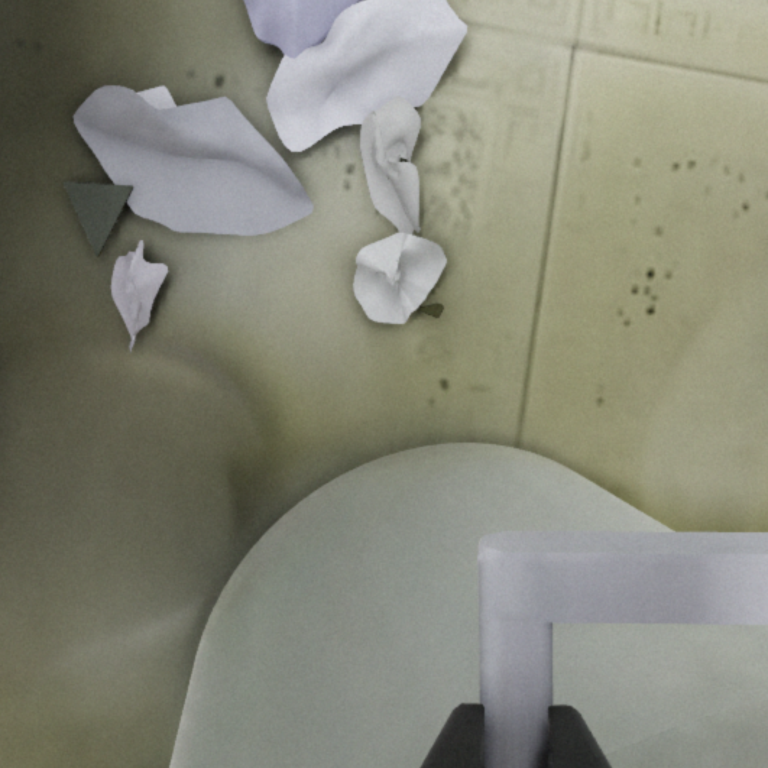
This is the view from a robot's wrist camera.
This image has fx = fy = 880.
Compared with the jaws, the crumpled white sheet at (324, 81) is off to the left.
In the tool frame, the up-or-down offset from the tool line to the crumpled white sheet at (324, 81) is 4.5 cm up.
